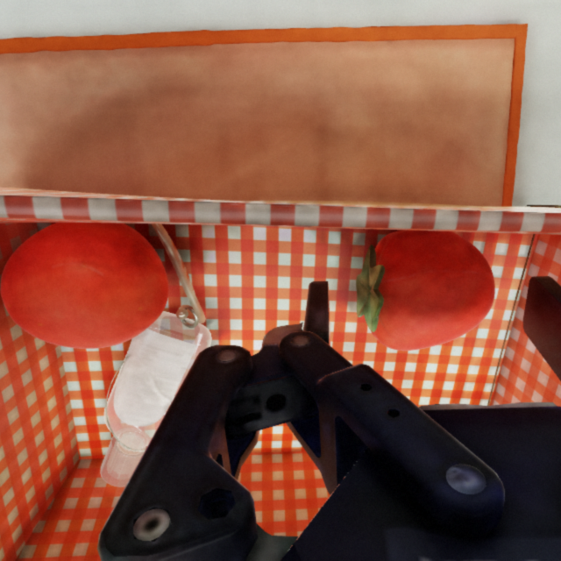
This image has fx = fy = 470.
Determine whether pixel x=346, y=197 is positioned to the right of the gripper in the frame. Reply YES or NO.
NO.
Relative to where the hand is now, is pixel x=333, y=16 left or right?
left
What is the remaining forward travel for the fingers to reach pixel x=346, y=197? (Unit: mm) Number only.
45
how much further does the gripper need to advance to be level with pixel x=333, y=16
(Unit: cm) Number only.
4.7
